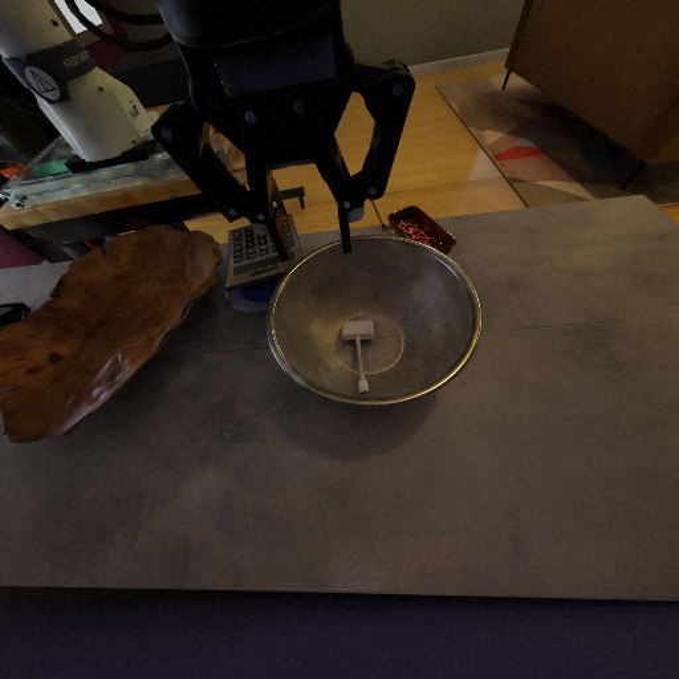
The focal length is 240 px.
Range to the brown wooden tray at pixel (146,297)? (in inches) Just the number.
Answer:
14.4
For this image, determine the depth of the white adapter at pixel (353,329). (in inches) Just the number.
Answer:
11.3
Say whether the silver metal bowl at pixel (418,364) is located less than 20 inches from the camera that shot this. True or false?
Answer:
true
Depth reading at pixel (185,511)? (in inches) Just the number.
Answer:
8.9
Is it pixel (268,89) or pixel (12,605) that's closer to the camera?
Answer:
pixel (268,89)
What's the extra depth of pixel (505,279) beyond pixel (580,356)? (in inches) Just the number.
Answer:
2.4
